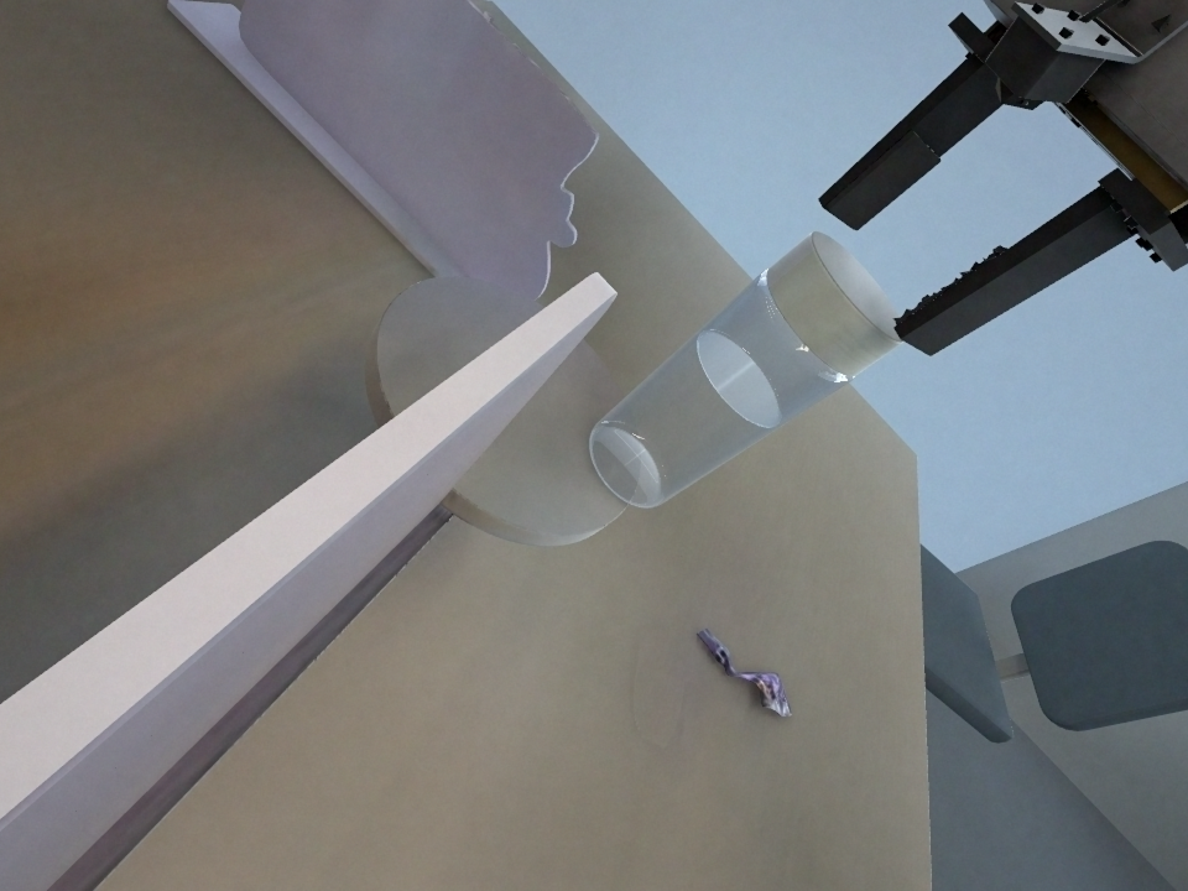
Query: The clear plastic container located at (707,379): how wide in cm?
Result: 6.5
Query: Give me the depth of the clear plastic container located at (707,379). Use cm.
Result: 32.0
Query: The purple wrapper located at (777,698) is how far from the mauve divider panel located at (64,783) in cm?
Result: 62.5
